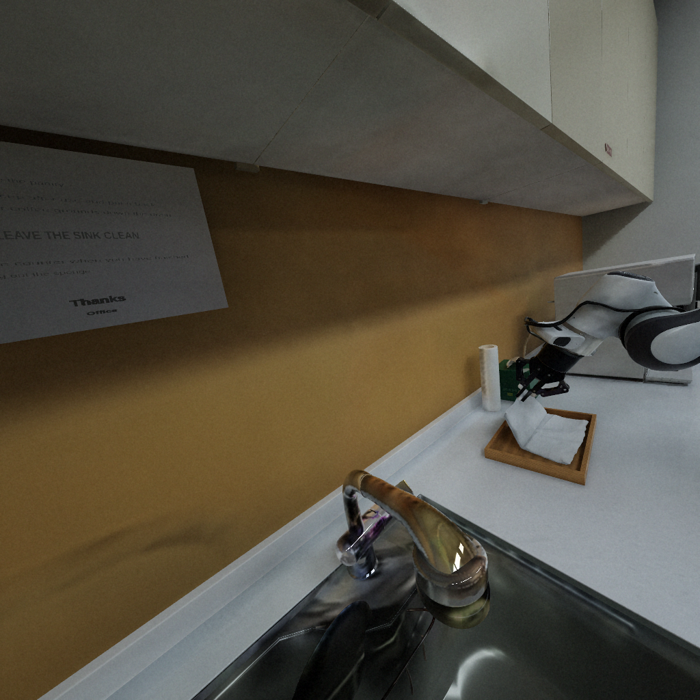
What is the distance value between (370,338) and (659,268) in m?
0.929

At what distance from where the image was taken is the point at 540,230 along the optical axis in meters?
1.302

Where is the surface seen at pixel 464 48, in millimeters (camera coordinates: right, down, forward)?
(122, -322, 288)

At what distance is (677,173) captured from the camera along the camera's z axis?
4.697ft

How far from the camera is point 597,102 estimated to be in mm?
649

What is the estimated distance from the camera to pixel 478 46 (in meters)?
0.305

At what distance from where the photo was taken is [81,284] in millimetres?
334

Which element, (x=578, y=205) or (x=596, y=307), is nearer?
(x=596, y=307)

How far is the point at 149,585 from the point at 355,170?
775mm

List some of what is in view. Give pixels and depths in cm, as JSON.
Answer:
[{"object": "white paper roll", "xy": [492, 396], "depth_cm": 88.2}, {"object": "wooden tray", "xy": [526, 461], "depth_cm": 61.0}, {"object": "white towel", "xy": [528, 422], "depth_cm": 71.4}, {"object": "faucet", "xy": [443, 578], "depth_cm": 20.4}]

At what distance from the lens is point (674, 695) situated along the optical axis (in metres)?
0.312

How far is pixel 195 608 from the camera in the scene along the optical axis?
41.3 centimetres

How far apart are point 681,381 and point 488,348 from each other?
58.3 centimetres

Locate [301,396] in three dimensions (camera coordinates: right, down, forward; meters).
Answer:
(-0.096, 0.092, 0.531)

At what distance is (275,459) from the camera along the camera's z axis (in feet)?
1.646

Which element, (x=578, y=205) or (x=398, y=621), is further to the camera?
(x=578, y=205)

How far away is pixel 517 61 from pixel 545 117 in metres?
0.118

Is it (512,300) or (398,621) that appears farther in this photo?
(512,300)
